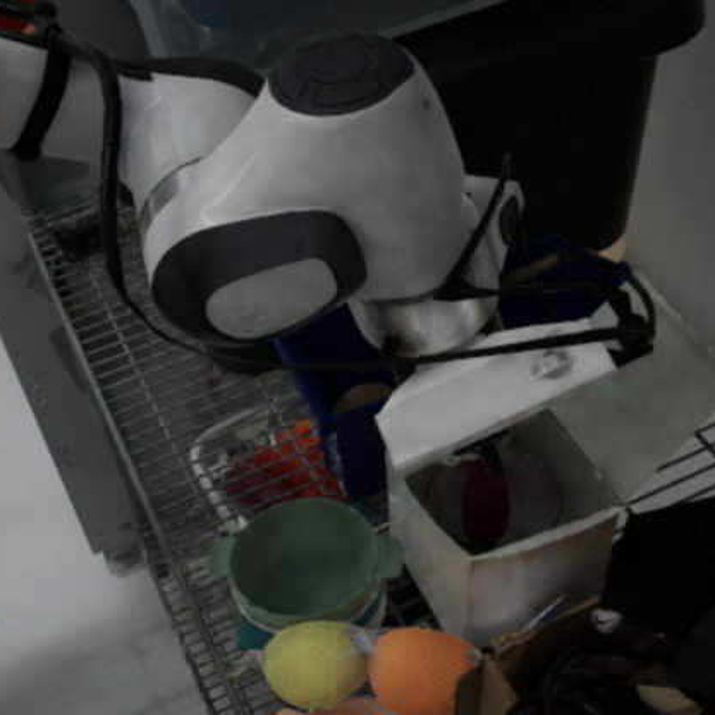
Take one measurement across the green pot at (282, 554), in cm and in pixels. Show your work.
Real span ≈ 12.4 cm
Edges: (246, 611), (358, 512)
Span in the image = √((358 - 246)² + (611 - 512)²) = 149 px
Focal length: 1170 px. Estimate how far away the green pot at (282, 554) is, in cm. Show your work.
Depth = focal length · real span / span in the image = 1170 · 12.4 / 149 = 97.4 cm
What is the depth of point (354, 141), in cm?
55.5
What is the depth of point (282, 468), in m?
1.554
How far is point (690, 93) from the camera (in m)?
1.921
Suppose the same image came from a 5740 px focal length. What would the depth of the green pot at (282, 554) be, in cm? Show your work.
Depth = focal length · real span / span in the image = 5740 · 12.4 / 149 = 477.7 cm
